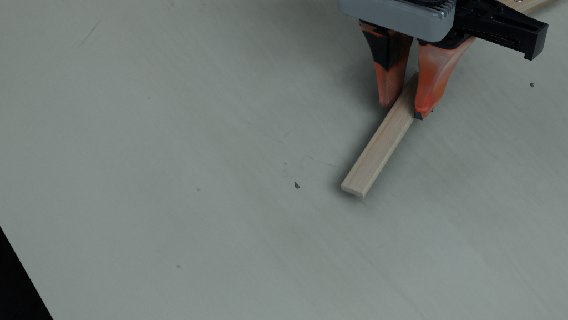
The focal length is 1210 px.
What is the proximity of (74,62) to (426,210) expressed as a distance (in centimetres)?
30.5

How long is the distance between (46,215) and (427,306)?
0.278 meters

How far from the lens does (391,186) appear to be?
2.736 ft

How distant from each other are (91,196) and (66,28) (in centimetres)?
16.5

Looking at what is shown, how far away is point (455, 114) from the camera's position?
0.861m

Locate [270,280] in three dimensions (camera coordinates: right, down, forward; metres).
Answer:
(-0.009, 0.080, 0.805)

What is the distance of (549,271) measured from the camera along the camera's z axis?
780 mm

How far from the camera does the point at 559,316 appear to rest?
762mm

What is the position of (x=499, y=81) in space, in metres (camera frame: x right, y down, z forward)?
(0.155, -0.056, 0.872)

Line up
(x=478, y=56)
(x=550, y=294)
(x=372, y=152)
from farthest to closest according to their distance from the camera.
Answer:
(x=478, y=56) > (x=372, y=152) > (x=550, y=294)

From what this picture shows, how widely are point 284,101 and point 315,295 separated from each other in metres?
0.163

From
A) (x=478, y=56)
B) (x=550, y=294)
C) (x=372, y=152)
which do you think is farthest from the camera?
(x=478, y=56)

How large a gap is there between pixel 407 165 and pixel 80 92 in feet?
0.848

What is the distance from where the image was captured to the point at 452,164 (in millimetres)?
837

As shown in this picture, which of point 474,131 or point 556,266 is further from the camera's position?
point 474,131

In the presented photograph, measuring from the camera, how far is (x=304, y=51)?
0.913 meters

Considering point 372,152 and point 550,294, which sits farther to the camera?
point 372,152

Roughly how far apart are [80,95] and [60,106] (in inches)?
0.69

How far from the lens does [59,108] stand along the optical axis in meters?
0.915

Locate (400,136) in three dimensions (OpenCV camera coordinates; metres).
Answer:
(0.080, -0.016, 0.832)

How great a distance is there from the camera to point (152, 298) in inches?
31.90

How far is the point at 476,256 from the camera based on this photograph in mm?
794

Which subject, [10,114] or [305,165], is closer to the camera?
[305,165]
